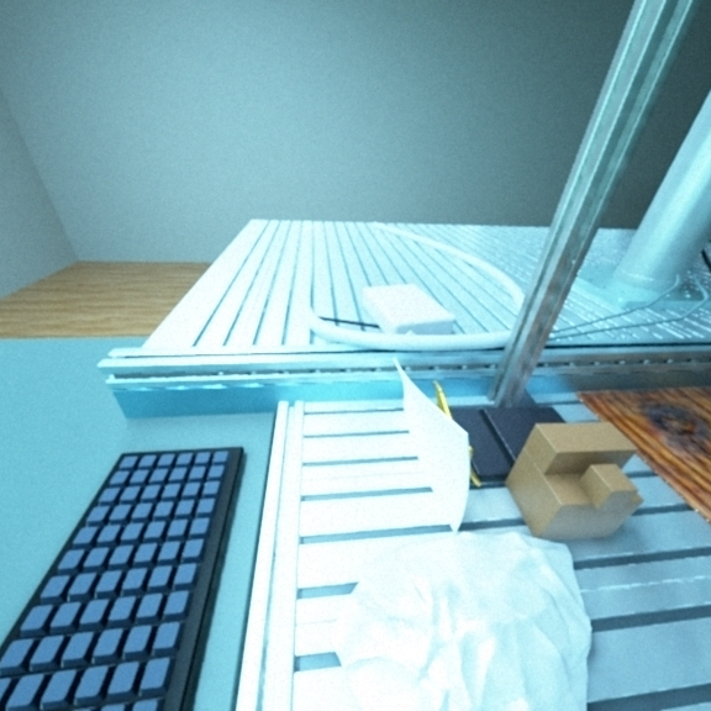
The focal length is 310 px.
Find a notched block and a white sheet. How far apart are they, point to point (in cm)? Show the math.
Notched block: pixel (565, 462), depth ~ 26.5 cm
White sheet: pixel (437, 437), depth ~ 28.0 cm
Gap in the image plane ~ 10.8 cm
Depth gap = 28.0 - 26.5 = 1.5 cm
Total distance = sqrt(gap in the image plane**2 + depth gap**2) = sqrt(10.8**2 + 1.5**2) = 10.9 cm
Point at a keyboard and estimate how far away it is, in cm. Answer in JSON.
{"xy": [83, 638], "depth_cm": 21.3}
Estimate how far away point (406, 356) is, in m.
0.40
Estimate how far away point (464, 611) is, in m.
0.21
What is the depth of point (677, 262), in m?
0.61
